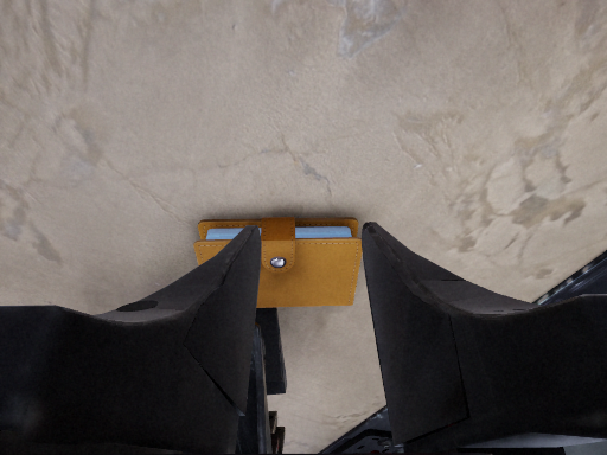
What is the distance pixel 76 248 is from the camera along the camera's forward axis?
0.255 m

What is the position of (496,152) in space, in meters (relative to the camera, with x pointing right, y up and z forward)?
(0.112, 0.044, 0.216)

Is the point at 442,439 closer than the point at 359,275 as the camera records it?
Yes

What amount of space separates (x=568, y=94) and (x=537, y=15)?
0.160 feet

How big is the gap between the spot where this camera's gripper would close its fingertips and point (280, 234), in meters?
0.086

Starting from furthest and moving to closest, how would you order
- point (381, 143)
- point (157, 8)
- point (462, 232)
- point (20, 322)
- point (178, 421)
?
1. point (462, 232)
2. point (381, 143)
3. point (157, 8)
4. point (178, 421)
5. point (20, 322)

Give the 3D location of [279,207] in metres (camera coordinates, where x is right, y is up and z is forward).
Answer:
(-0.016, 0.012, 0.238)

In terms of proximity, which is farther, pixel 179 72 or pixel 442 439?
pixel 179 72

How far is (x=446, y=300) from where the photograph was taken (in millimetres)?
73

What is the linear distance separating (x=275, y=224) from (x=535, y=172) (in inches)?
6.38

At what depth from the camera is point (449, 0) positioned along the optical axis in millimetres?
163

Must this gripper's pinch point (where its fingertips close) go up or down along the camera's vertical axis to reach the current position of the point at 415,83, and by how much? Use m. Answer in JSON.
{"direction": "up", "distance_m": 0.069}

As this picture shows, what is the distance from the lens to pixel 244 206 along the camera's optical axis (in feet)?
0.775

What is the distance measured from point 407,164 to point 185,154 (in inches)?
5.03

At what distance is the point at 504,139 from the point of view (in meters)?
0.211

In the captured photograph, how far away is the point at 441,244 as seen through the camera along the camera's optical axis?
26.7cm

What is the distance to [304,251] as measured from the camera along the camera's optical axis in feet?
0.771

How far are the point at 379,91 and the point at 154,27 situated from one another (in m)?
0.109

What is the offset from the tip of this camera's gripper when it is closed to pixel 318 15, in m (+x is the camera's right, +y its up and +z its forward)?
(0.004, 0.090, 0.021)

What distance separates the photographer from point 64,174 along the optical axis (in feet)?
0.705

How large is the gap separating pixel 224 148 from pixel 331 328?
0.198 metres

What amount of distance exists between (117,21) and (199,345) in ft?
0.510

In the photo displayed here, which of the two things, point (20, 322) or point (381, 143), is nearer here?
point (20, 322)

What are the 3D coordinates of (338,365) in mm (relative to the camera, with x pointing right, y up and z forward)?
(36, -142, 382)

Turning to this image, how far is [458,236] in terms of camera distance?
26.2 cm

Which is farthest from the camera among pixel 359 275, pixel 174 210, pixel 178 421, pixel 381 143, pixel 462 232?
pixel 359 275

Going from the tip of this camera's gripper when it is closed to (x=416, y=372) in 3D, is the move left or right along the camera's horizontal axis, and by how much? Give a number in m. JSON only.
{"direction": "right", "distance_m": 0.023}
